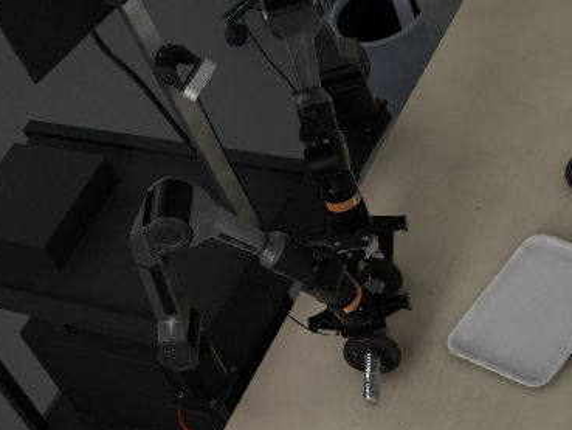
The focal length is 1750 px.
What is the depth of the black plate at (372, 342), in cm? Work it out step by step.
Physical size ≈ 9.4 cm
Edges: (342, 349), (402, 355)
Apparent size = √((402 − 342)² + (355 − 349)²) = 60 px
Depth = focal length × physical size ÷ apparent size = 1750 × 9.4 ÷ 60 = 274.2 cm
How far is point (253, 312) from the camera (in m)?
2.939
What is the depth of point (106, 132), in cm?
343.2
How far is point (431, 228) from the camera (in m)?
2.953
